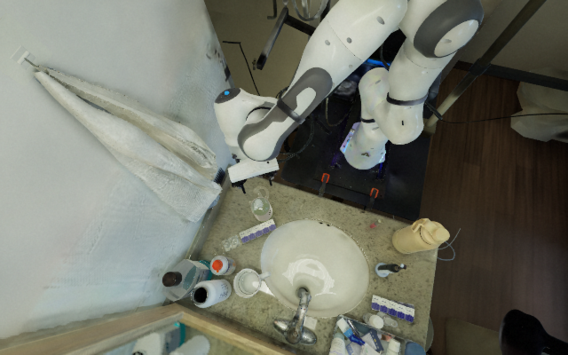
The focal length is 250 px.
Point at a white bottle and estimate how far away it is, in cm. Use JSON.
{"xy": [209, 289], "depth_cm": 73.8}
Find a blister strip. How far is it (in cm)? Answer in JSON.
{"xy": [254, 232], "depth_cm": 101.2}
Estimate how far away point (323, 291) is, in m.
1.066
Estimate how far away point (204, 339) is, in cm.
69.1
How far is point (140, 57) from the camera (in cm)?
47.7
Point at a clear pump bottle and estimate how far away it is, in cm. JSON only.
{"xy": [258, 207], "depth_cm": 90.6}
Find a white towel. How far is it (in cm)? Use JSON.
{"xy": [106, 114], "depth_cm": 38.6}
